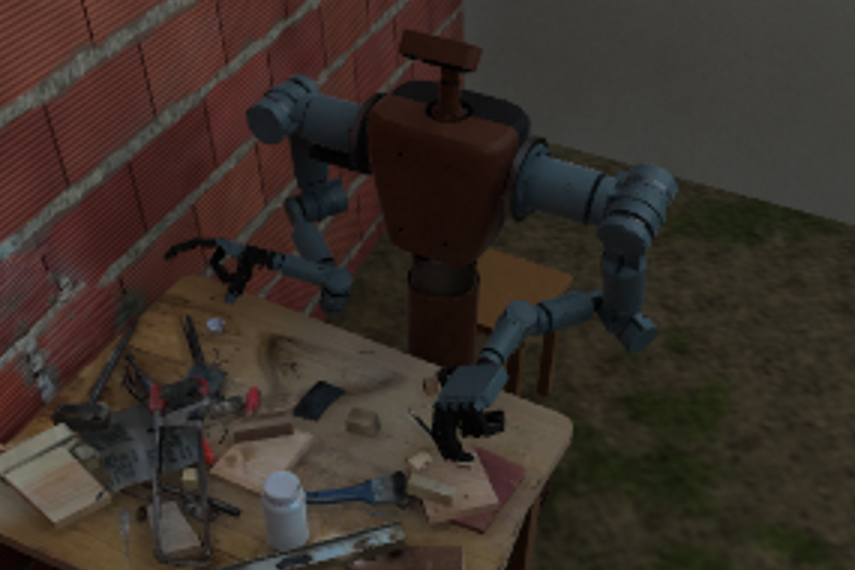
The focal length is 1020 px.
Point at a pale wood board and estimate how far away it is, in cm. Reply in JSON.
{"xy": [76, 499], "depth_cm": 188.2}
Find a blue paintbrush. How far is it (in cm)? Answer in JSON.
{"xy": [373, 493], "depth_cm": 190.0}
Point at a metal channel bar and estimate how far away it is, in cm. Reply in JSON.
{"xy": [268, 568], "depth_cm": 175.8}
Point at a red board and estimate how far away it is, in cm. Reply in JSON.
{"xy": [499, 469], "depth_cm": 193.8}
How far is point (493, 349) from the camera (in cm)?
188.4
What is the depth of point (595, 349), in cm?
331.6
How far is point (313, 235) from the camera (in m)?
2.315
